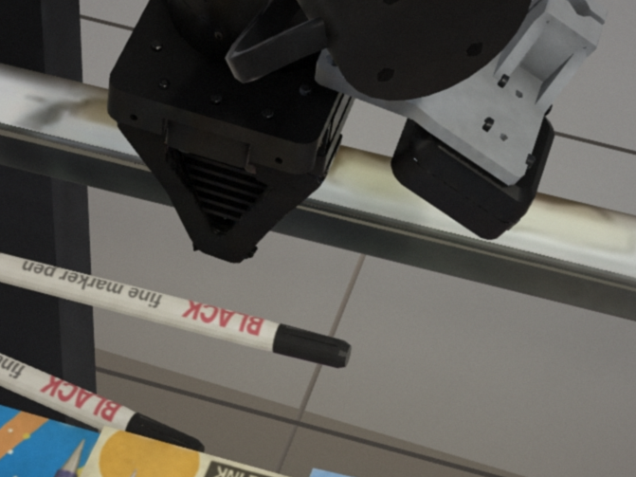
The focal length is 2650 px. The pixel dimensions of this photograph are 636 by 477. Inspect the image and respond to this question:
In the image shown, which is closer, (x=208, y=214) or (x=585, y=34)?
(x=585, y=34)

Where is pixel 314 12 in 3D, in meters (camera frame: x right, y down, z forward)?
(-0.001, -0.059, 0.689)

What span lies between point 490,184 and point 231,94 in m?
0.081

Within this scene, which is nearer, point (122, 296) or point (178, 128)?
point (178, 128)

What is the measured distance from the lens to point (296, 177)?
802mm

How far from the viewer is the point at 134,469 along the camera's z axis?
0.839 m

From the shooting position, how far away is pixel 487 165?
780mm

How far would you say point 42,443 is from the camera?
84.7 centimetres

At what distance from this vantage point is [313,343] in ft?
2.925

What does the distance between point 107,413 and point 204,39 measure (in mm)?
148

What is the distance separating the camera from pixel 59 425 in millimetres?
853

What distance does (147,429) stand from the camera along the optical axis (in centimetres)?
86.5

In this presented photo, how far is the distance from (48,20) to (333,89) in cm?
36.4

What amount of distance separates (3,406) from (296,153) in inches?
5.94

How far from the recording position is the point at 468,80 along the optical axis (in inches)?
31.11

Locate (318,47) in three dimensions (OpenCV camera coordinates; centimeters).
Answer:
(0.0, -4.9, 68.7)

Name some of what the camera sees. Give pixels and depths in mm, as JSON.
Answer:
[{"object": "white marker", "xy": [202, 320], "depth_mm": 898}]
